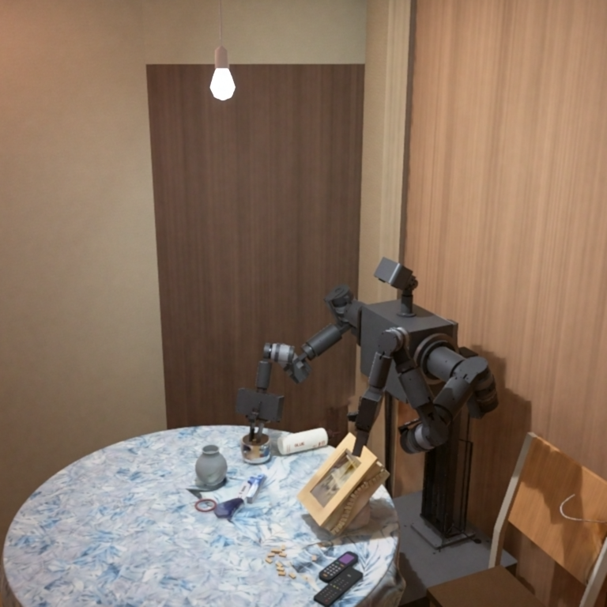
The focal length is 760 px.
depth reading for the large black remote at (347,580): 2.02 meters.
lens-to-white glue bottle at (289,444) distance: 2.64 meters.
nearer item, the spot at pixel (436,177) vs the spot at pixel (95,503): The spot at pixel (95,503).
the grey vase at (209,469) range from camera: 2.42 meters.
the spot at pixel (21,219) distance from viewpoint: 2.78 meters.
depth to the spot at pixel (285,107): 3.00 meters.
